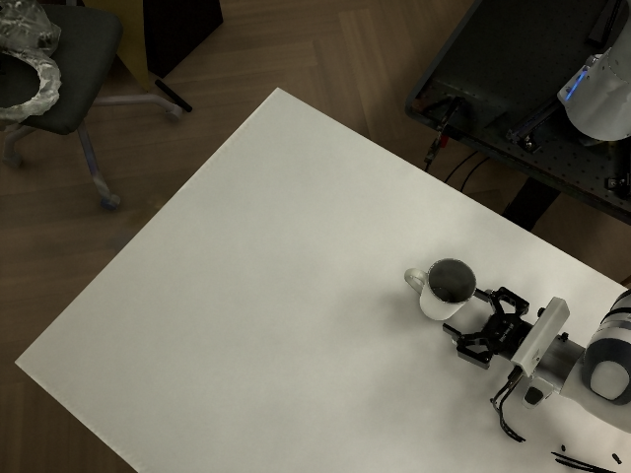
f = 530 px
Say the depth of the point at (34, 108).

around 1.54 meters

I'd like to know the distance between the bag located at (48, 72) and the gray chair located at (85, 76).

around 0.10 meters

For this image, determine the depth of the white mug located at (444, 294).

around 1.03 meters

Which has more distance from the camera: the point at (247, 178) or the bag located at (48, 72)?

the bag located at (48, 72)

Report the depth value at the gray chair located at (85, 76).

around 1.66 meters

